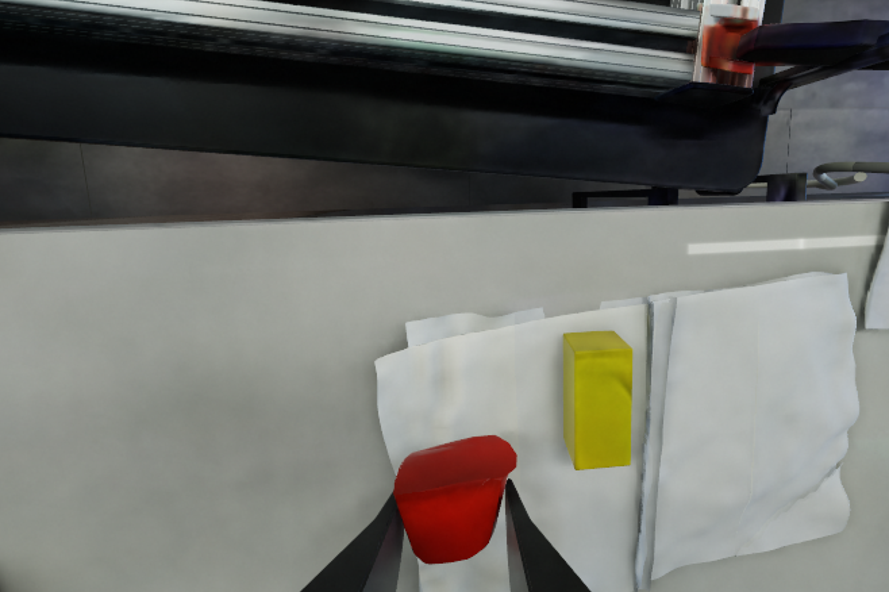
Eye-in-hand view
**Could you tell me how far to the left or right the yellow block at column 605, row 362 is from the fingers? I need it in metres.**
0.071 m right

**How far is it from the fingertips to the white power cable? I need it in metres.**
0.381 m

